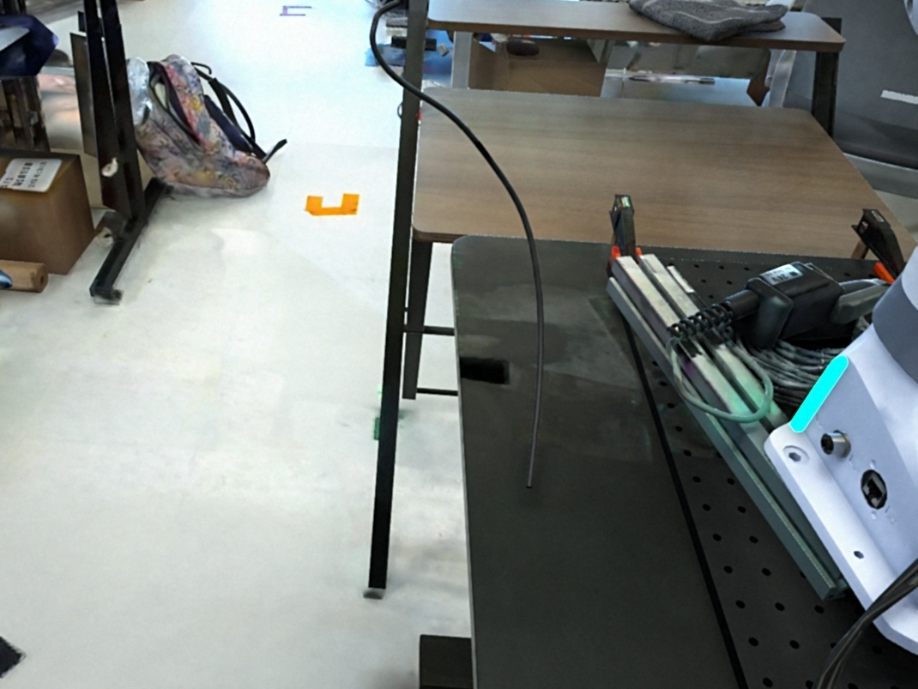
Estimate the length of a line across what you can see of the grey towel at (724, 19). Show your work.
Physical size ≈ 23.2 cm
Edges: (628, 5), (783, 29)
Size in pixels = √((783 − 628)² + (29 − 5)²) = 157 px
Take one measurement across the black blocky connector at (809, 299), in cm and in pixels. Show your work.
Physical size ≈ 6.7 cm
Edges: (804, 264), (816, 338)
Size in pixels = √((816 − 804)² + (338 − 264)²) = 75 px
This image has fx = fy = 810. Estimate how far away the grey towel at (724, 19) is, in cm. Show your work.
Depth = focal length × physical size / size in pixels = 810 × 23.2 / 157 = 119.7 cm
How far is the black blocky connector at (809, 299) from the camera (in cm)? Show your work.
Depth = focal length × physical size / size in pixels = 810 × 6.7 / 75 = 72.4 cm
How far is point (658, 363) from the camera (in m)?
0.70
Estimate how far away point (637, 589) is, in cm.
53.9
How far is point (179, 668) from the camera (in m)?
1.27
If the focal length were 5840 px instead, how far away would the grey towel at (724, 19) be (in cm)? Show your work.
Depth = focal length × physical size / size in pixels = 5840 × 23.2 / 157 = 863.0 cm
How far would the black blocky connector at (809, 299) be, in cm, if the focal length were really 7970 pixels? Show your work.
Depth = focal length × physical size / size in pixels = 7970 × 6.7 / 75 = 712.0 cm
